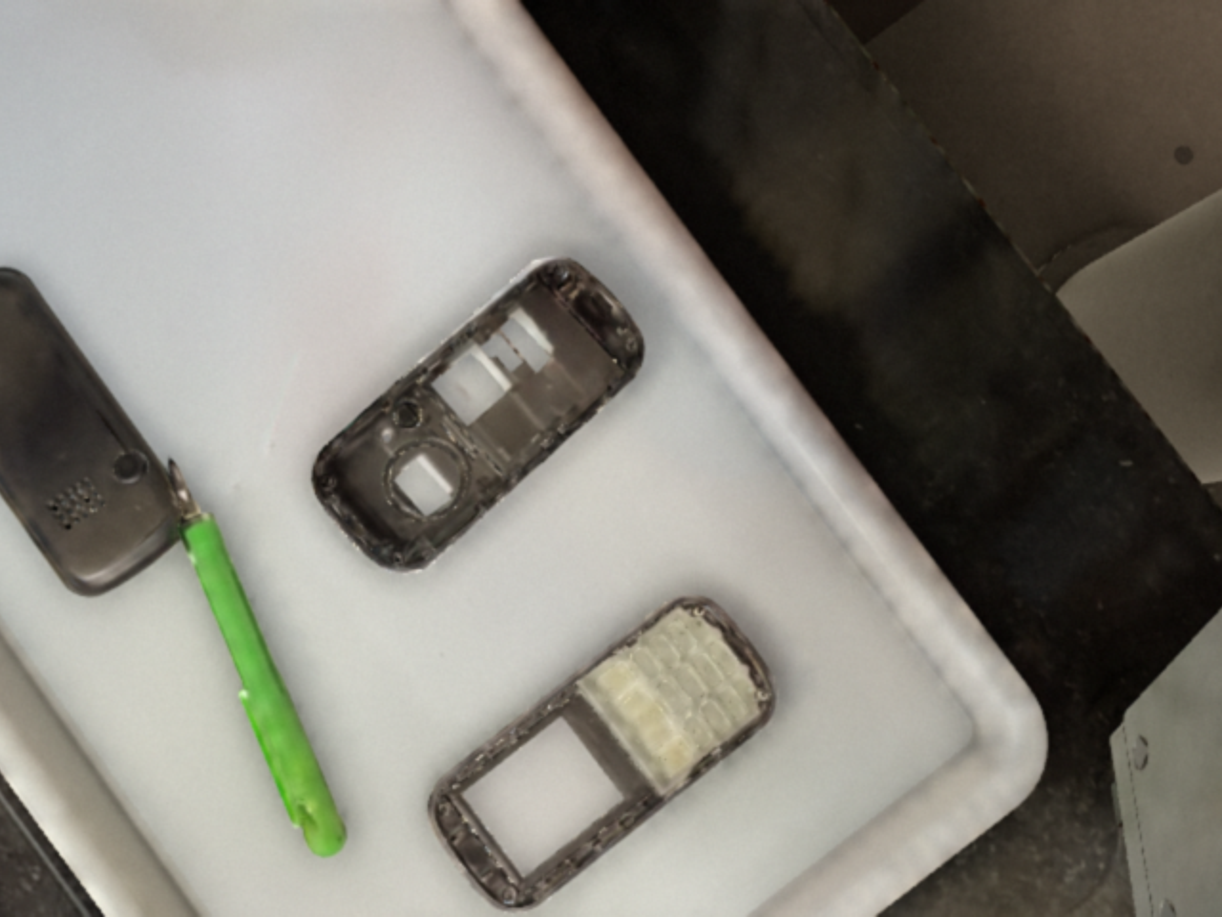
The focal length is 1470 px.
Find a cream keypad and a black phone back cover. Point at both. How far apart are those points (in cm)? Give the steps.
Cream keypad: at (690, 682), depth ≈ 42.1 cm
Black phone back cover: at (60, 419), depth ≈ 41.8 cm
Offset across the image ≈ 19.5 cm
Depth offset = 42.1 - 41.8 = 0.3 cm
Distance = sqrt(offset across the image^2 + depth offset^2) = sqrt(19.5^2 + 0.3^2) = 19.5 cm
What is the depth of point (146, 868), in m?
0.408
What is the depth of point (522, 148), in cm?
43.9
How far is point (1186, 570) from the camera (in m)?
0.439
